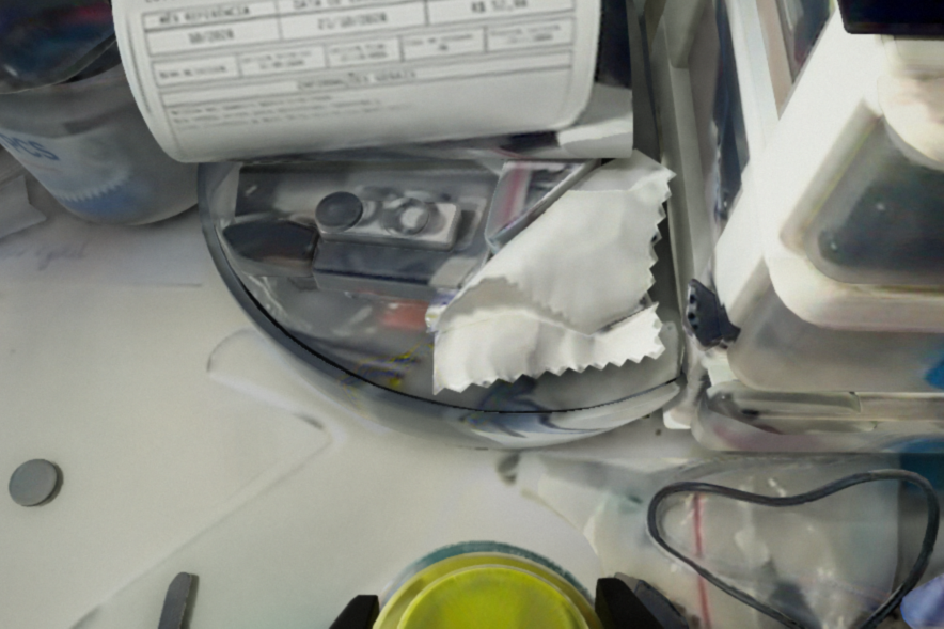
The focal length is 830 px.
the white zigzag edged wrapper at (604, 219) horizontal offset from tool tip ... right by 3 cm
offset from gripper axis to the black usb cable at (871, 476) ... right by 11 cm and down by 5 cm
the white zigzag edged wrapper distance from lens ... 22 cm
